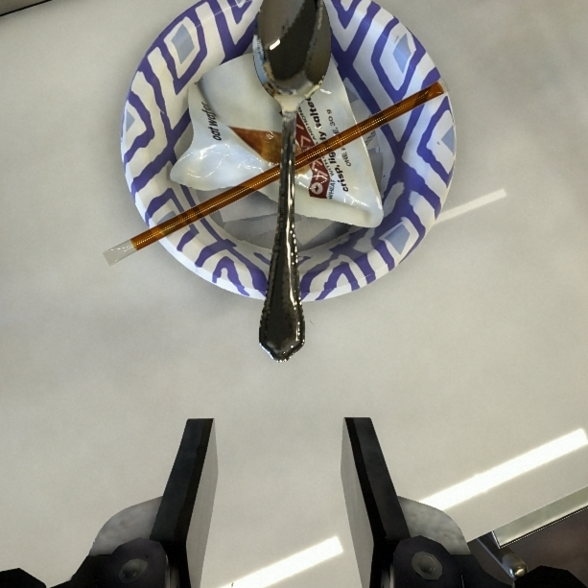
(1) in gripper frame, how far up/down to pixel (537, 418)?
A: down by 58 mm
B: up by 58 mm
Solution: A
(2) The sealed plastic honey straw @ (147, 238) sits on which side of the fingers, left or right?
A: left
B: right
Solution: A
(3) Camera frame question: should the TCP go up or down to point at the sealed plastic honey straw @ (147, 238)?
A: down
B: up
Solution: B
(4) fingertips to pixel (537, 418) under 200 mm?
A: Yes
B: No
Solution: A
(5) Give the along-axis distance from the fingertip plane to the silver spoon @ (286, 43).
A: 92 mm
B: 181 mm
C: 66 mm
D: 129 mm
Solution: D
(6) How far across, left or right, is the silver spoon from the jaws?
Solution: right by 3 mm
